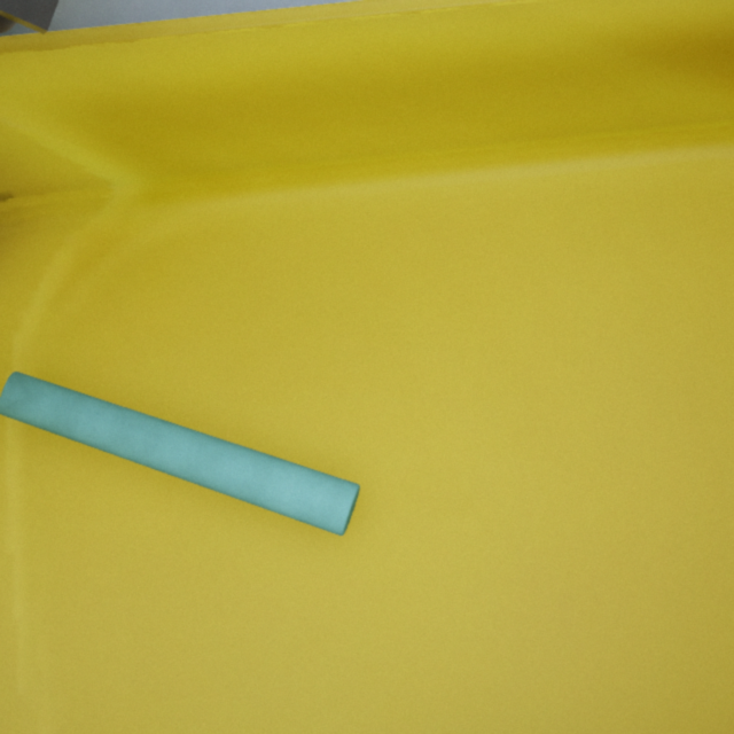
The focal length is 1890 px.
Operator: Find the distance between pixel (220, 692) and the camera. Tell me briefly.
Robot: Approximately 14.6 inches.
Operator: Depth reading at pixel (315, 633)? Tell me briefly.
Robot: Close to 14.7 inches.
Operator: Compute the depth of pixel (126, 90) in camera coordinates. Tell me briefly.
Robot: Looks like 13.6 inches.
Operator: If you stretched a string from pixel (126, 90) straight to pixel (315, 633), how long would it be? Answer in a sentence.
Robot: It comes to 4.4 inches.
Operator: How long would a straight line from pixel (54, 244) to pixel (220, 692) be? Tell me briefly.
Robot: approx 3.8 inches
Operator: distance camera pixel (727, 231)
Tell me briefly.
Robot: 15.2 inches.
